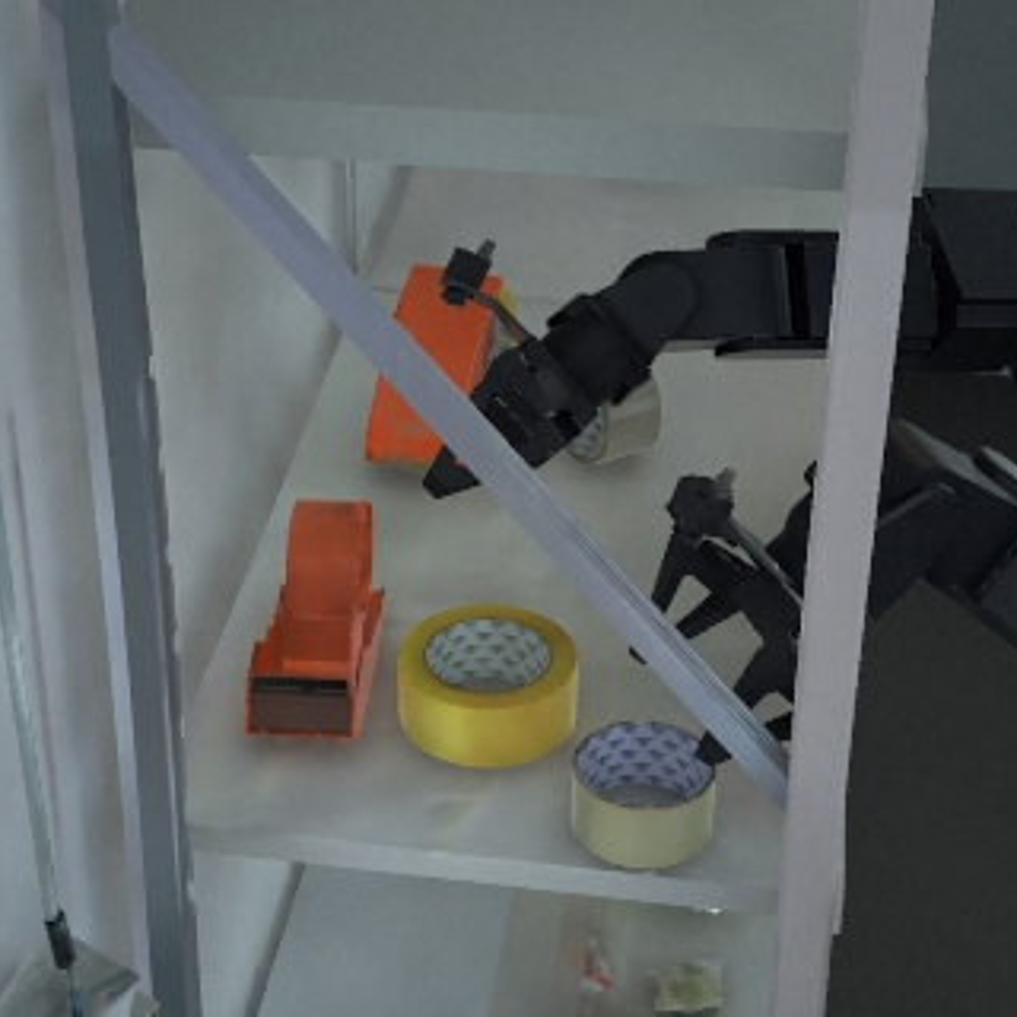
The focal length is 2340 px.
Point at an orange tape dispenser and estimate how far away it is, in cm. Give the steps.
Pixel: (332, 649)
Edge pixels: (300, 736), (340, 499)
Span in pixels = sqrt((340 - 300)**2 + (736 - 499)**2) = 240 px
True span ~ 14.7 cm
Distance = focal length * true span / span in pixels = 2340 * 14.7 / 240 = 143.3 cm
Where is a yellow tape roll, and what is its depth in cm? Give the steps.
Pixel: (500, 653)
Edge pixels: (397, 686), (578, 686)
Span in pixels = 578 - 397 = 181 px
True span ~ 11.1 cm
Distance = focal length * true span / span in pixels = 2340 * 11.1 / 181 = 143.5 cm
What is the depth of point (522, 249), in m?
2.034
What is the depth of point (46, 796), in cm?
127.9
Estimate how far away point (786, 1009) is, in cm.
130.2
